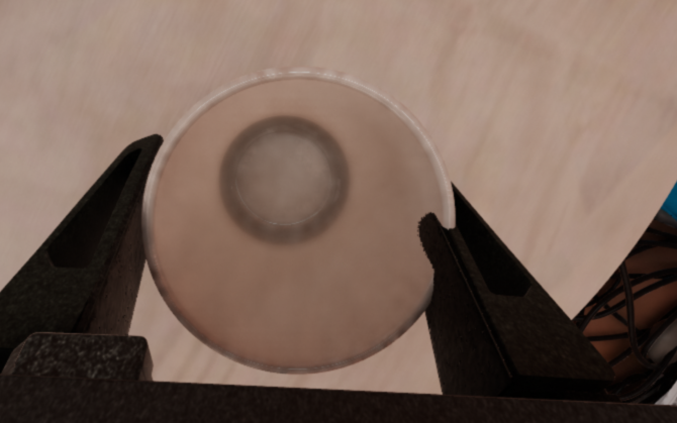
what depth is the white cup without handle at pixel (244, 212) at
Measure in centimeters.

Approximately 18.6 centimeters.

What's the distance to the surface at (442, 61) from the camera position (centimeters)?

22.0 centimeters.

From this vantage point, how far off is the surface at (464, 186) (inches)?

9.3 inches from the camera.

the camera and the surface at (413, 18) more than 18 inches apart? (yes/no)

No

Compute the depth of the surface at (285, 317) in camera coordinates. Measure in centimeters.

It's roughly 12.2 centimeters from the lens.

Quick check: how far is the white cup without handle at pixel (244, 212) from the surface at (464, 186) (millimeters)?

Approximately 123 millimeters.

